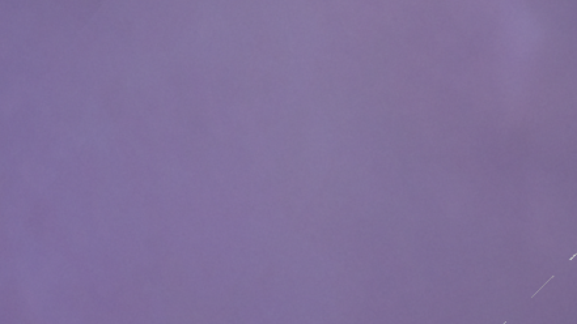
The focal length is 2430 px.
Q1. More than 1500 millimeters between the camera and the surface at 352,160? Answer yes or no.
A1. No

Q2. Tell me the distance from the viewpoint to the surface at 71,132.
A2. 958 millimeters

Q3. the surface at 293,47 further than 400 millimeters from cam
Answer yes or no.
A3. Yes

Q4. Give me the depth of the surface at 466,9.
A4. 830 millimeters

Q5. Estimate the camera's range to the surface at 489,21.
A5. 825 millimeters

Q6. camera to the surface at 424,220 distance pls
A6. 855 millimeters

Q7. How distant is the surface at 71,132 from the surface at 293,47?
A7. 120 millimeters

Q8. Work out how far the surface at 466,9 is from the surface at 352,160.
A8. 76 millimeters

